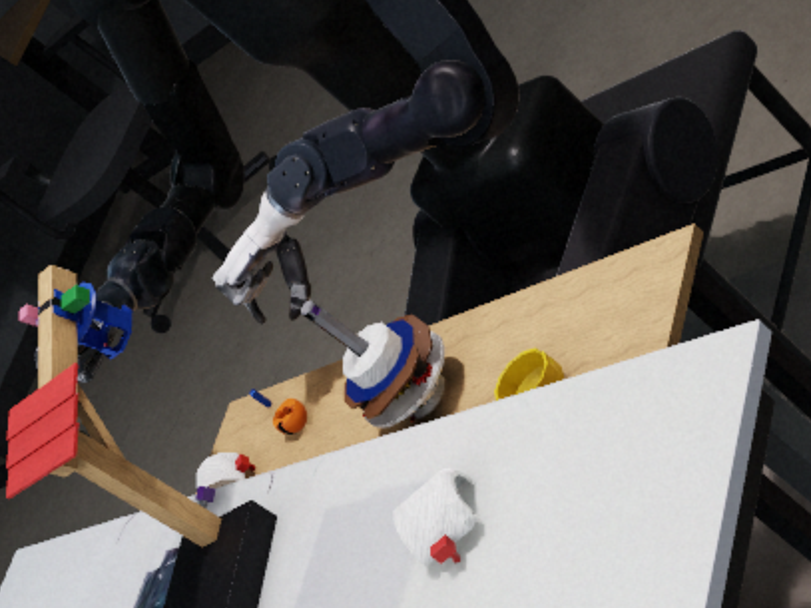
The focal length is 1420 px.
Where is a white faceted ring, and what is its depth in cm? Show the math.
Pixel: (377, 359)
Edges: (348, 394), (404, 320)
Apparent span = √((404 − 348)² + (394 − 320)²) = 93 px
Actual span ≈ 10.6 cm
Distance = focal length × actual span / apparent span = 1420 × 10.6 / 93 = 161.8 cm
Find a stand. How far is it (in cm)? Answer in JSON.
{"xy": [212, 567], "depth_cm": 156.9}
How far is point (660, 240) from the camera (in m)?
1.476
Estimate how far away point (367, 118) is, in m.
1.579
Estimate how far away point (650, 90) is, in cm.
205.8
